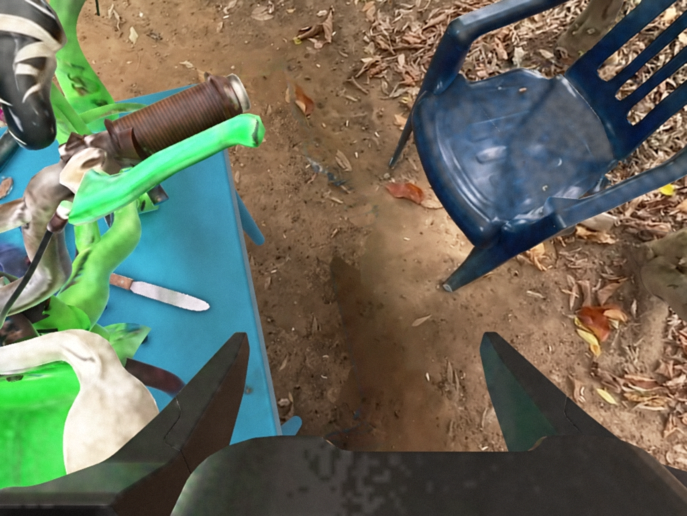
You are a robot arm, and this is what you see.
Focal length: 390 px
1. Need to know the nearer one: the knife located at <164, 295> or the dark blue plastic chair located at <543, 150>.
The knife is the nearer one.
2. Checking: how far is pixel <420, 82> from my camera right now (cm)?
About 145.9cm.
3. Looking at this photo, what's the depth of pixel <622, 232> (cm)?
Its depth is about 126.4cm.
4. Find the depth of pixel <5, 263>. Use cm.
Its depth is about 56.9cm.
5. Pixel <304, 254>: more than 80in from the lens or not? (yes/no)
No
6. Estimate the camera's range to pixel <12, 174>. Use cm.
It's about 67.4cm away.
